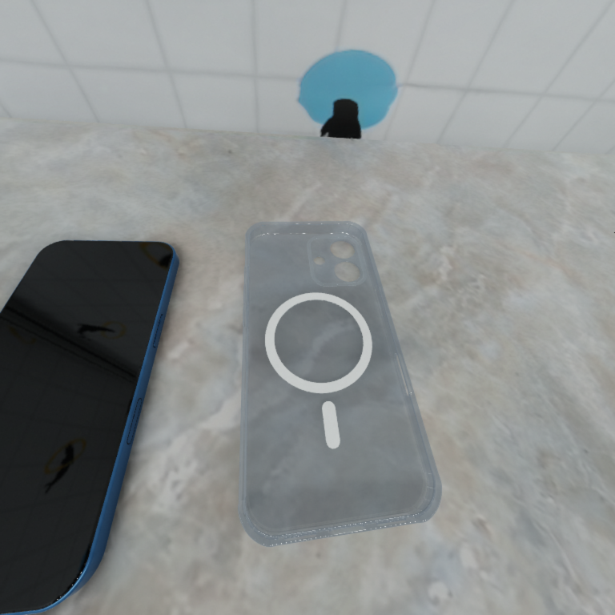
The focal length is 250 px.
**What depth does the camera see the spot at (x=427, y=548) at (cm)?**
9.3 centimetres

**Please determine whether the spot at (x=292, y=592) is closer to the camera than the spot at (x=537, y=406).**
Yes

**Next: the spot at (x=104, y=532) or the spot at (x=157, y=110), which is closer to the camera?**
The spot at (x=104, y=532)

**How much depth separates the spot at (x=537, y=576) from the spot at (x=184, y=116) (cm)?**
14.7 centimetres

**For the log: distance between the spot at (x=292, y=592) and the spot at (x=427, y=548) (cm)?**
5.0 centimetres

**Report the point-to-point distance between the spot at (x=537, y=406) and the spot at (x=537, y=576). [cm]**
6.5 centimetres

